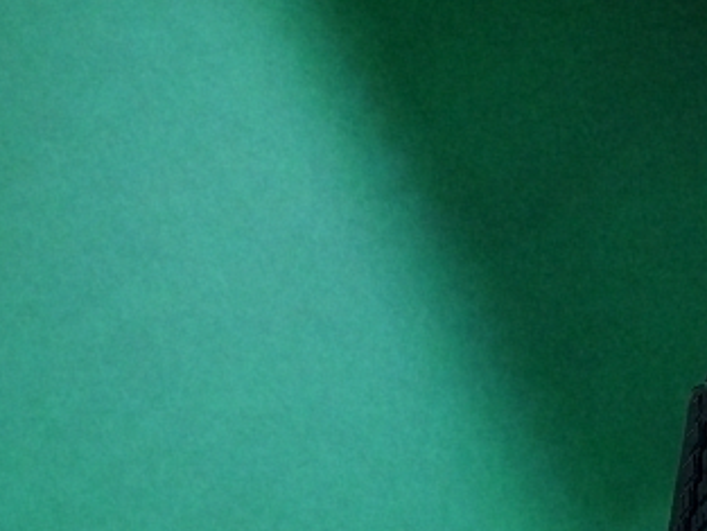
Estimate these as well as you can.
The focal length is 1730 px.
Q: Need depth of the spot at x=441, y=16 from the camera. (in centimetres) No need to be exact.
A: 23 cm
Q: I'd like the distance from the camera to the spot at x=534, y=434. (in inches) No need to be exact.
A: 8 in
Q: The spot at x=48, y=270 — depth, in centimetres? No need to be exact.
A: 20 cm
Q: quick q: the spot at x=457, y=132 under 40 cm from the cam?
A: yep
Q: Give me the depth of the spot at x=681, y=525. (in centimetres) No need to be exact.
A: 11 cm
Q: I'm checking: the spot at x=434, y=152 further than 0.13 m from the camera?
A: yep
